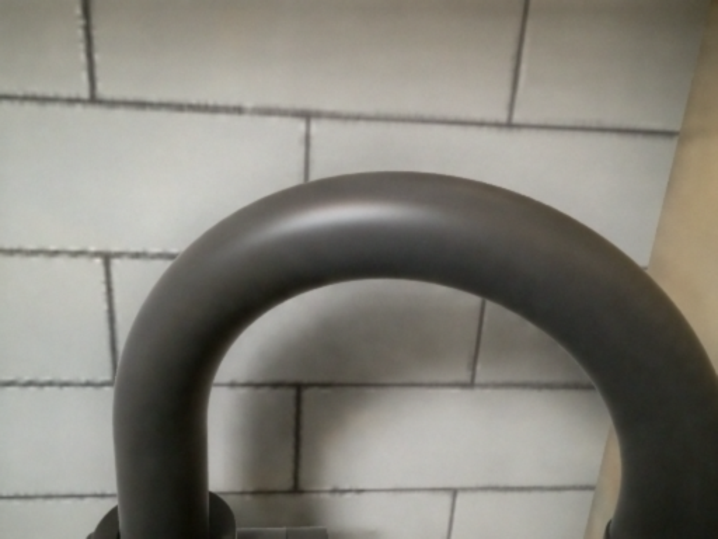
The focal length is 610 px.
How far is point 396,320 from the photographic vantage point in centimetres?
16.8

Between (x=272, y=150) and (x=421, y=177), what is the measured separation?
54 mm

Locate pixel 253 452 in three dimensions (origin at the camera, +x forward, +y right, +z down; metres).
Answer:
(0.178, -0.031, 0.053)

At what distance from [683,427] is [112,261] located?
13.0cm

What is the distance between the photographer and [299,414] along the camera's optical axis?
0.574 feet

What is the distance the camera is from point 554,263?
0.100 meters

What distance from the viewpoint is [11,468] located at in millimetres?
172

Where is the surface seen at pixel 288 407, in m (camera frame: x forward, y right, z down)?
(0.174, -0.020, 0.039)

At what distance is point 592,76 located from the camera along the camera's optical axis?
14.9 cm

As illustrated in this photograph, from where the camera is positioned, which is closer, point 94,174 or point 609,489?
point 94,174

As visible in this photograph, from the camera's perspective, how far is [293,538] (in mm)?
160

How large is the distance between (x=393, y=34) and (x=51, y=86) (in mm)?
79

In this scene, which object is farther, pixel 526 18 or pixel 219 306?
pixel 526 18

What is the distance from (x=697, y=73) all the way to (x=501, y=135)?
50mm

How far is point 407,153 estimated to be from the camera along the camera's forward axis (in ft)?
0.498

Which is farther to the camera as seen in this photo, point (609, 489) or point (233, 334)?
point (609, 489)

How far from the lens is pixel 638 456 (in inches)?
4.38
